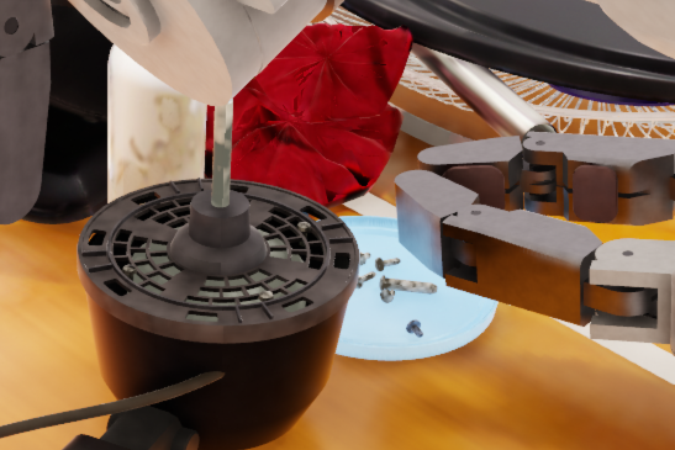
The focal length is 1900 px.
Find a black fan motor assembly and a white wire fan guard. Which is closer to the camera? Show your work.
Black fan motor assembly: pixel (169, 289), depth: about 83.0 cm
White wire fan guard: pixel (665, 115), depth: about 104.5 cm
Depths: 83.0 < 104.5
Closer: black fan motor assembly
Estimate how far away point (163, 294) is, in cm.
82.7
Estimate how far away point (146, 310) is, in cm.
81.6
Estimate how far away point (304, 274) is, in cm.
84.3
